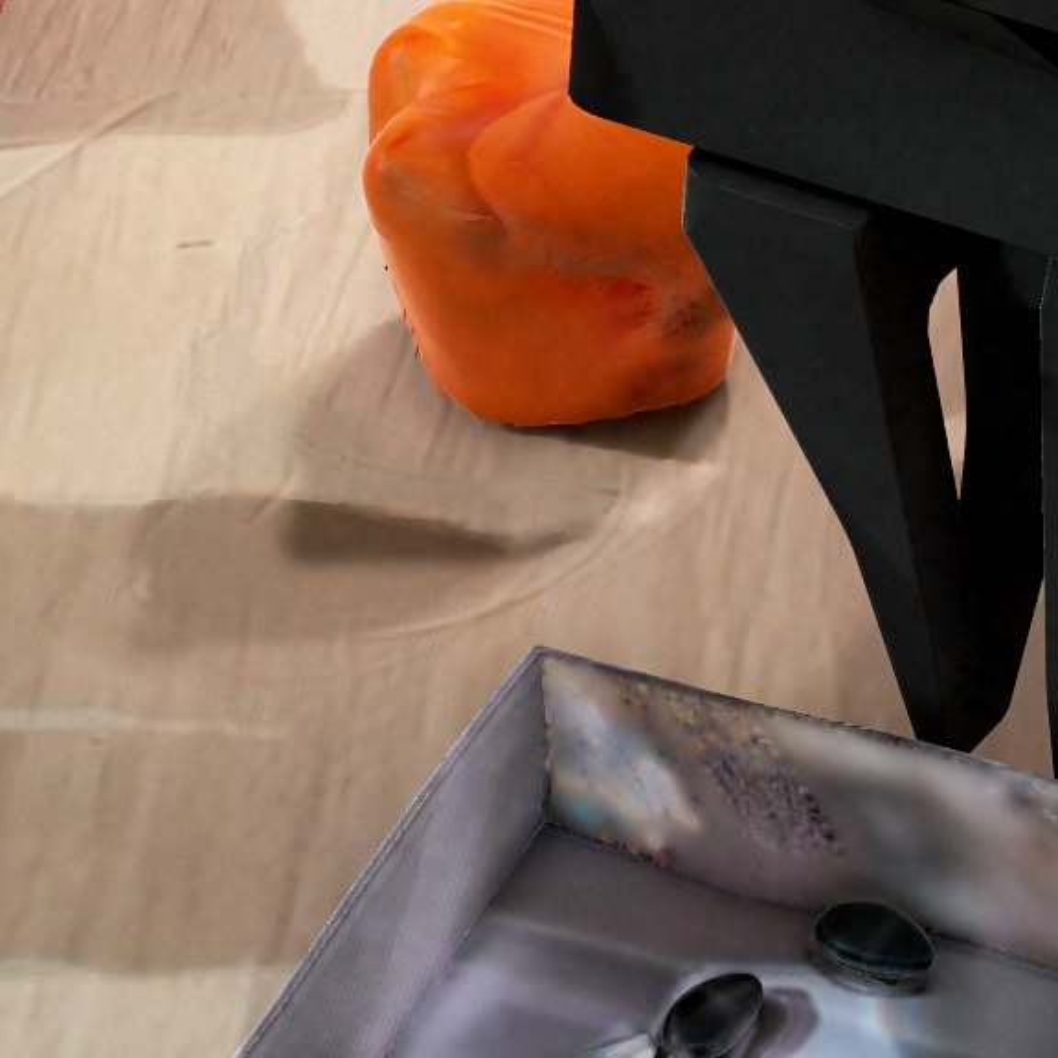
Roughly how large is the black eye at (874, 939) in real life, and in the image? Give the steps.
Physical span ≈ 1.3 cm
Endpoints: (817, 917), (932, 962)
Span in the image = sqrt((932 - 817)^2 + (962 - 917)^2) = 123 px
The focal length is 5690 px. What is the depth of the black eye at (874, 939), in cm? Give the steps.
Depth = focal length * physical span / span in the image = 5690 * 1.3 / 123 = 60.1 cm
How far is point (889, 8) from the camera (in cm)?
51.1
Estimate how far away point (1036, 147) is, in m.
0.51
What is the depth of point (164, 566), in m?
0.63
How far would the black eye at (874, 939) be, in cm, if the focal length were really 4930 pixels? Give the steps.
Depth = focal length * physical span / span in the image = 4930 * 1.3 / 123 = 52.1 cm
